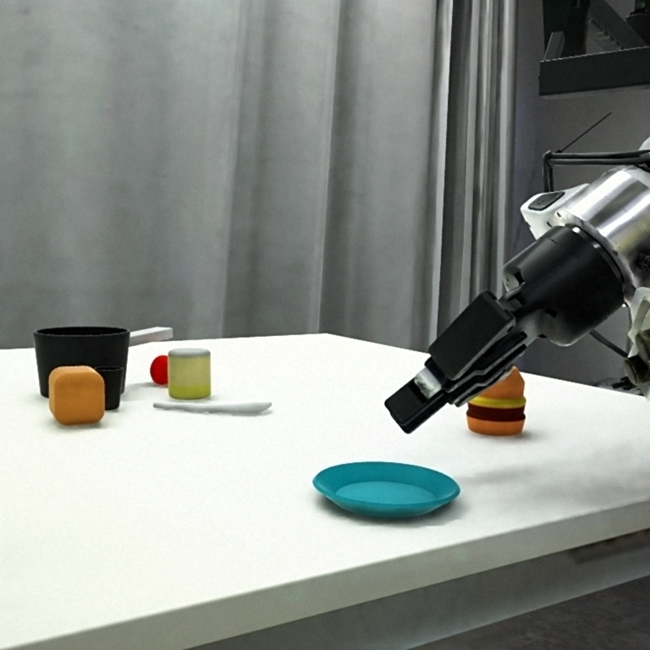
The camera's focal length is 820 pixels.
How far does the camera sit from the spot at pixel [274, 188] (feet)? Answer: The spot at pixel [274, 188] is at a depth of 7.3 feet.
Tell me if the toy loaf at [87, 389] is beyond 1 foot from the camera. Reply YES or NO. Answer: YES
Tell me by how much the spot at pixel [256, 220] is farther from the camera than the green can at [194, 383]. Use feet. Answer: Relative to the camera, the spot at pixel [256, 220] is deeper than the green can at [194, 383] by 4.5 feet.
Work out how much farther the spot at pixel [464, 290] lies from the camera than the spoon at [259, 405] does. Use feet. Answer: The spot at pixel [464, 290] is more remote from the camera than the spoon at [259, 405] by 5.5 feet.
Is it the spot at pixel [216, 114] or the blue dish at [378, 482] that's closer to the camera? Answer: Of the two, the spot at pixel [216, 114] and the blue dish at [378, 482], the one nearest the camera is the blue dish at [378, 482].
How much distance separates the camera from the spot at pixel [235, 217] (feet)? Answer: The spot at pixel [235, 217] sits 7.2 feet from the camera.
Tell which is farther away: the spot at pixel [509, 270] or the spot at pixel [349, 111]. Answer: Comparing the spot at pixel [509, 270] with the spot at pixel [349, 111], the object at greater depth is the spot at pixel [349, 111].
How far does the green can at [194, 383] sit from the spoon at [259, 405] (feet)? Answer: The Euclidean distance from the spoon at [259, 405] to the green can at [194, 383] measures 0.3 feet.
